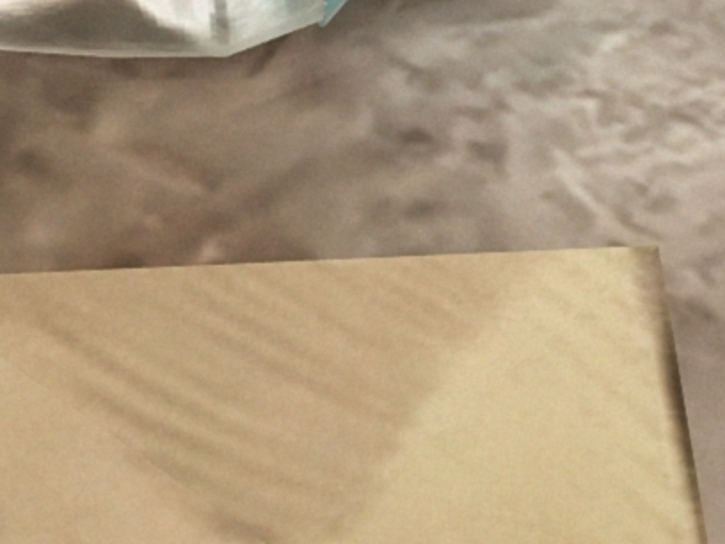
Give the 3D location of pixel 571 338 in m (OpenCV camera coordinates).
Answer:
(0.019, 0.006, 0.104)

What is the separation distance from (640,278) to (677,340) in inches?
4.62

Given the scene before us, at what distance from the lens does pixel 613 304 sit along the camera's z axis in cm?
10.6

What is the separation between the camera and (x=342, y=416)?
0.099 metres

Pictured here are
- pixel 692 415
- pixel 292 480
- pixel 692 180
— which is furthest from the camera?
pixel 692 180

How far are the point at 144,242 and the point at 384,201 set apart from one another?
50 millimetres

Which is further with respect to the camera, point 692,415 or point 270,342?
point 692,415

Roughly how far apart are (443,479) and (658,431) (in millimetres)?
20

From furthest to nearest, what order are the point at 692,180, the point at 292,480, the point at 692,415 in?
the point at 692,180
the point at 692,415
the point at 292,480

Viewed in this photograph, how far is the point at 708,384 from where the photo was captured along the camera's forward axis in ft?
0.706

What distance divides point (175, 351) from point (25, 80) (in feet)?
0.539

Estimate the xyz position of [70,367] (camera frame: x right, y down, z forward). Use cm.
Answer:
(-2.6, 0.8, 10.0)

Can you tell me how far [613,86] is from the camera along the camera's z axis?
24.5 cm

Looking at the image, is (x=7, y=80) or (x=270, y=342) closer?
(x=270, y=342)

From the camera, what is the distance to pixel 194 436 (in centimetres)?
9.7

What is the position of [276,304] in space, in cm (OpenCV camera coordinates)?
(-0.8, 0.3, 10.4)

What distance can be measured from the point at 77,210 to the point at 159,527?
0.149 m

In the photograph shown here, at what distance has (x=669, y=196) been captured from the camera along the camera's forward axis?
0.765 ft

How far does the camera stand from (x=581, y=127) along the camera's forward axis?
24.1cm

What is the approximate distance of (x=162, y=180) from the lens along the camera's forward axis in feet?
0.773

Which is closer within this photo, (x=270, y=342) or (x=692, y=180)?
(x=270, y=342)

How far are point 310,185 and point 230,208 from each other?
0.017m

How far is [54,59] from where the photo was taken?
25.0 centimetres
